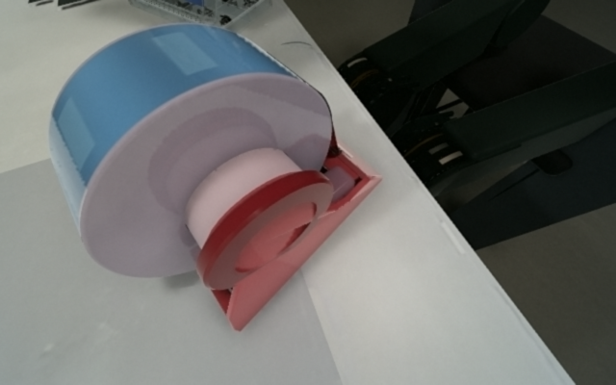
Operator: Can you see whether the spot at pixel <395, 29> or the tape at <175, 188> is farther from the camera?
Robot: the spot at pixel <395, 29>
Operator: What's the depth of the spot at pixel <355, 342> in this frame?
Robot: around 90 mm
Operator: So how far away from us is the spot at pixel <582, 59> in this picture?
Robot: around 561 mm
Operator: Tell me the distance from the camera to the spot at pixel <508, 85>.
Robot: around 534 mm
Operator: Is the spot at pixel <389, 21> located more distant from the camera compared to the spot at pixel <164, 299>? Return a boolean.
Robot: true
